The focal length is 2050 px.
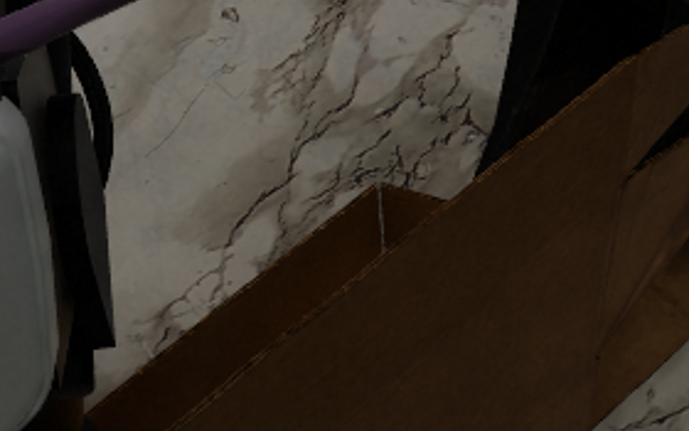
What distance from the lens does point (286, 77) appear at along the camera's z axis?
2.447ft

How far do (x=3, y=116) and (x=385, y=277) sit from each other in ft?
0.500

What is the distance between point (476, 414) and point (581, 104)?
11.1 centimetres

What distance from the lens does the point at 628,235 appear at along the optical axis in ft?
1.864

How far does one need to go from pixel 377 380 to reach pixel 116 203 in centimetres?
23.8

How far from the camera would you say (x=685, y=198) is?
1.938 feet

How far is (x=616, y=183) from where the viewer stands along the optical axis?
0.534 meters

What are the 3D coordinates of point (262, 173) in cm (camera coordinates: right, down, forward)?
(-2.9, -1.5, 72.1)

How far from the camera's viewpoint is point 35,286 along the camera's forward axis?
1.109 ft

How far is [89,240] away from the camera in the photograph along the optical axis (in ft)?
1.250

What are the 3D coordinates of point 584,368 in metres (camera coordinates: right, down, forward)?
(0.071, 0.045, 0.608)

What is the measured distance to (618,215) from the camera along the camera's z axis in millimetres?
551

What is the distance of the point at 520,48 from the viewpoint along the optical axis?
64.7 centimetres

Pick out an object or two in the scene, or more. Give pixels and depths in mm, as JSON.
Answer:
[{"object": "brown cardboard box", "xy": [289, 422], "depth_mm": 478}]
